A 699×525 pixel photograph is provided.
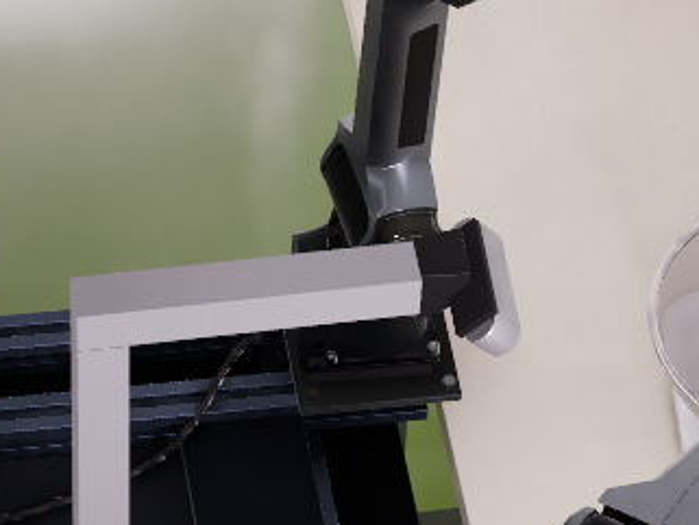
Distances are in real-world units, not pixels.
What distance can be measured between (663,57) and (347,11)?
0.236 metres

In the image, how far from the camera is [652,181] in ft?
12.243

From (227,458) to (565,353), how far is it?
0.840ft

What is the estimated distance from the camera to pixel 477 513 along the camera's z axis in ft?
11.594

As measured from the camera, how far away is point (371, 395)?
3557 mm

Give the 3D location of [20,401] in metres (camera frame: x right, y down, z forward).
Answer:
(-0.222, 0.094, 3.549)

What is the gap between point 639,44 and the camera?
381.7 centimetres

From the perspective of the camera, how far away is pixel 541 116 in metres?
3.769

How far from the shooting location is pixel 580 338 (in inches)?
143.13

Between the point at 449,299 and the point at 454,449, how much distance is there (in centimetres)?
52.8

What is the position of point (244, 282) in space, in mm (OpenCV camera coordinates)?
(-60, 11, 3018)

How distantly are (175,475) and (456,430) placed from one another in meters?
0.196

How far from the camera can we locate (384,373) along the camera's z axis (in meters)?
3.565

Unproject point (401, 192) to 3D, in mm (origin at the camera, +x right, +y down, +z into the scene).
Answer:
(34, -45, 3422)

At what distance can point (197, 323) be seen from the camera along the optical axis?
3.019 meters

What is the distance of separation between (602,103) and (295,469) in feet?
1.356

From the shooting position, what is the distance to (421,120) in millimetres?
3396
